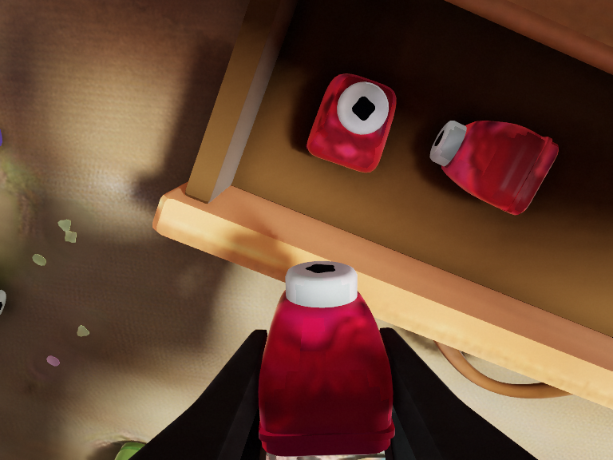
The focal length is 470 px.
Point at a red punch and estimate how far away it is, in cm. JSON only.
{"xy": [331, 406], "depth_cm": 8.5}
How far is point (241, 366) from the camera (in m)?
0.085
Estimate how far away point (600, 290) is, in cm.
18.7
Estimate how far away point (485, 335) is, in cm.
14.3
